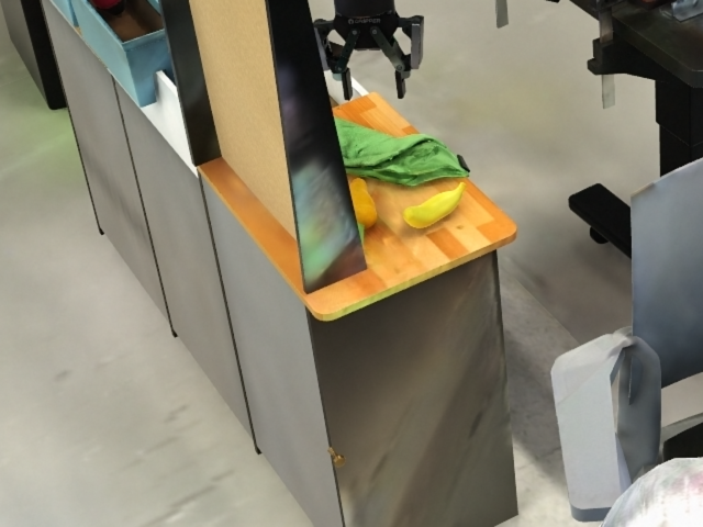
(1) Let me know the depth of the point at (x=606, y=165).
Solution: 3.35 m
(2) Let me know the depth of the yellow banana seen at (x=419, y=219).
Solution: 2.31 m
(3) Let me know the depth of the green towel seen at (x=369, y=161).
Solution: 2.43 m
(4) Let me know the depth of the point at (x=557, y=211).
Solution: 3.26 m
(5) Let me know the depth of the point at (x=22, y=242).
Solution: 3.37 m
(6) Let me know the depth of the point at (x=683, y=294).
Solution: 2.02 m
